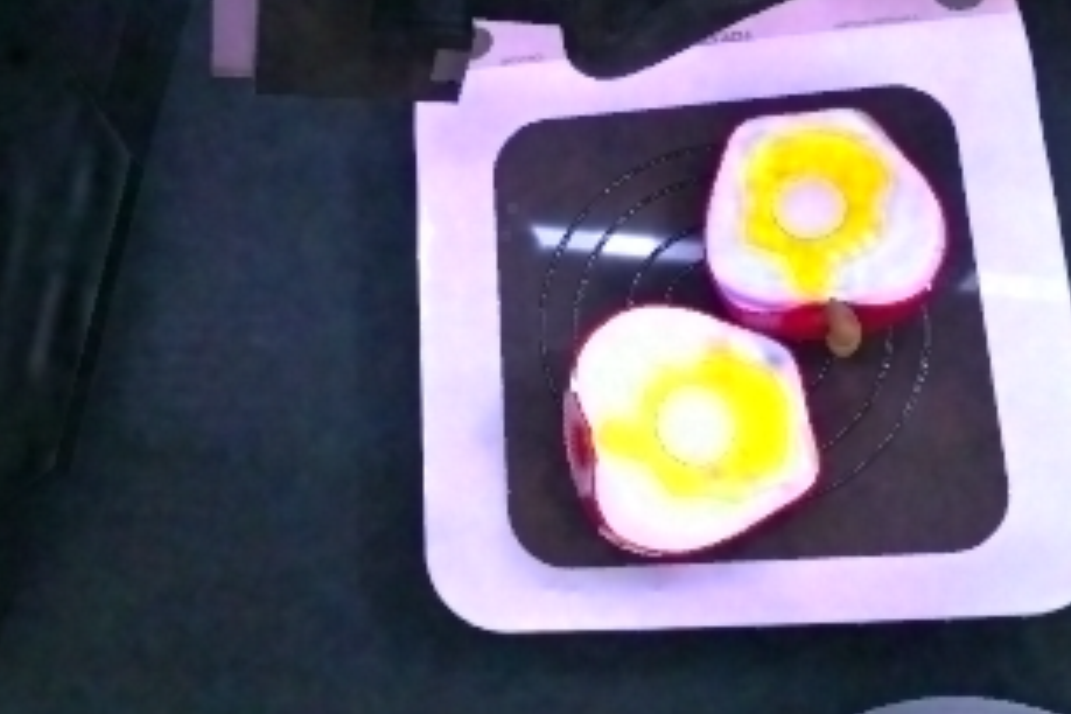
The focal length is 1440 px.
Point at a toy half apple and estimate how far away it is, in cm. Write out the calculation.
Location: (726, 414)
Edge pixels: (567, 451), (808, 396)
Apparent size = sqrt((808 - 567)^2 + (451 - 396)^2) = 247 px
Real size ≈ 5.5 cm
Depth = focal length * real size / apparent size = 1440 * 5.5 / 247 = 32.1 cm
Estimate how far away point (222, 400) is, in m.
0.40
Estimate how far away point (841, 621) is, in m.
0.32
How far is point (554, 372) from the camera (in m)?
0.35
